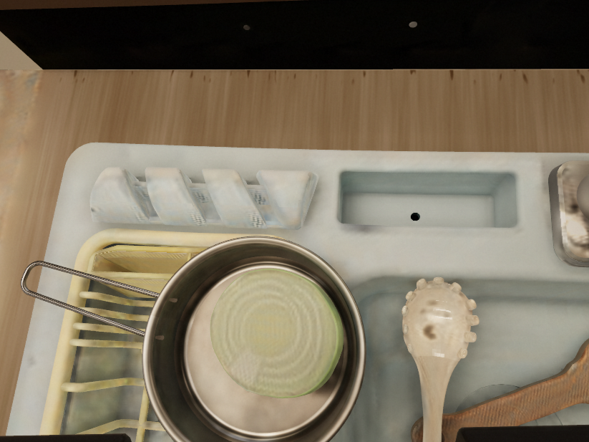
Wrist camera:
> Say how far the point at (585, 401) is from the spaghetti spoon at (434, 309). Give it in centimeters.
Just about 10.3 cm.
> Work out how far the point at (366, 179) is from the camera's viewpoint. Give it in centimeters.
It's about 25.7 cm away.
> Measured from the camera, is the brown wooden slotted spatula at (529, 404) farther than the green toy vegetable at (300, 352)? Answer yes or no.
Yes
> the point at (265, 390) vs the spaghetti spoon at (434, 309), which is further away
The spaghetti spoon at (434, 309) sits farther back.
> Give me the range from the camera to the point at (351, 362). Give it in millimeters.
That's 210 mm.
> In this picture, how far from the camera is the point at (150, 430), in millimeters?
About 274 mm from the camera.
